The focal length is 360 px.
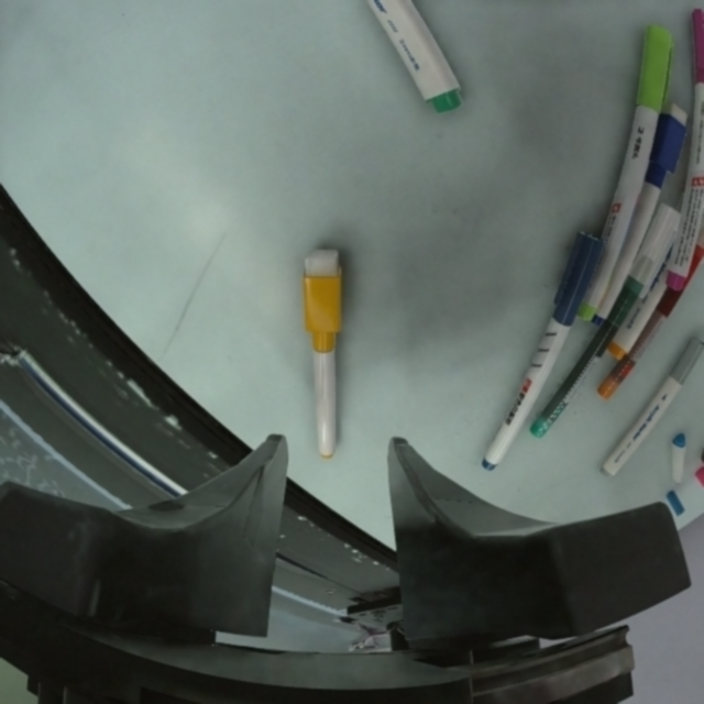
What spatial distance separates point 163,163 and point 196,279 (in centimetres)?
5.0

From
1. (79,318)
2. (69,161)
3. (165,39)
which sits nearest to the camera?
(165,39)

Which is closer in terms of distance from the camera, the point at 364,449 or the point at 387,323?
the point at 387,323

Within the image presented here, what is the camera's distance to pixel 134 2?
7.0 centimetres

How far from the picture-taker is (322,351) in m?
0.146

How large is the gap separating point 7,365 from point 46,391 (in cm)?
3.6

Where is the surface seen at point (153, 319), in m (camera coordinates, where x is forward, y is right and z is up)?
(0.147, -0.090, 0.015)

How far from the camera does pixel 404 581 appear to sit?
4.05 inches

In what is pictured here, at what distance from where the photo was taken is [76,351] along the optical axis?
14.9cm

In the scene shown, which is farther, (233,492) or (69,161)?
(69,161)

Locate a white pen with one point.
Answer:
(326,375)

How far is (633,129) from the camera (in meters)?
0.096

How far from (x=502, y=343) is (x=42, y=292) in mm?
224

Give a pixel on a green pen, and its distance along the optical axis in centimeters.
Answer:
[592,360], 15.3 centimeters

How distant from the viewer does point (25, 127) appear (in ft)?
0.292

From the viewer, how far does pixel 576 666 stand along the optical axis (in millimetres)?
24

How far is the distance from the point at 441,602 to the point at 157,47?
187 mm

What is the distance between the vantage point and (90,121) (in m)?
0.095

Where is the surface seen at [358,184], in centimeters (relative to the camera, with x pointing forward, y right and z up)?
(11.9, 0.2, 5.9)
